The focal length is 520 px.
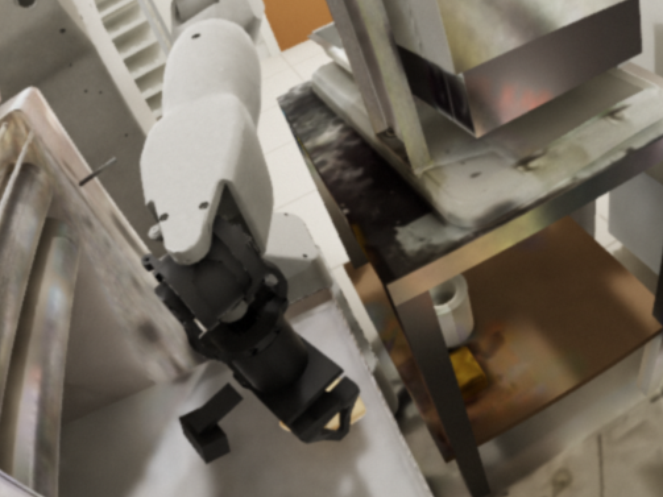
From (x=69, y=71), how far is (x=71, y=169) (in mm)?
249

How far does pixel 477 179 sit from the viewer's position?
54.3cm

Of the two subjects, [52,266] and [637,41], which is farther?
[637,41]

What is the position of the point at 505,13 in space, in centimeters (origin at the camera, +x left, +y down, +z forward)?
(-15.7, -21.3, 42.4)

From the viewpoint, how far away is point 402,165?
0.63 metres

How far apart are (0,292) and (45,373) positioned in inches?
2.72

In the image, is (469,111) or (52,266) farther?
(469,111)

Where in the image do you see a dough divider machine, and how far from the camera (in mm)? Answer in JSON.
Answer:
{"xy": [475, 50], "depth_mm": 437}

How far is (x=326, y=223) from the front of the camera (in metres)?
1.84

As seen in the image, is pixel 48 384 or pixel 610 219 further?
pixel 610 219

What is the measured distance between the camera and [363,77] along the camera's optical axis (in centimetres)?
61.2

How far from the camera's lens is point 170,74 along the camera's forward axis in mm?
475

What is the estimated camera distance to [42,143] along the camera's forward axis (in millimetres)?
428

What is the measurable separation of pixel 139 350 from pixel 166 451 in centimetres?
12.7

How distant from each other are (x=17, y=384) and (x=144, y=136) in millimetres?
496

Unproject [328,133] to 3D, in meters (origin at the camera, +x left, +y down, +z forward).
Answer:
(0.004, -0.175, 0.786)

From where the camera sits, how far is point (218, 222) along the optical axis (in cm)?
34.8

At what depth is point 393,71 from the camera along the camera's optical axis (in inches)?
19.92
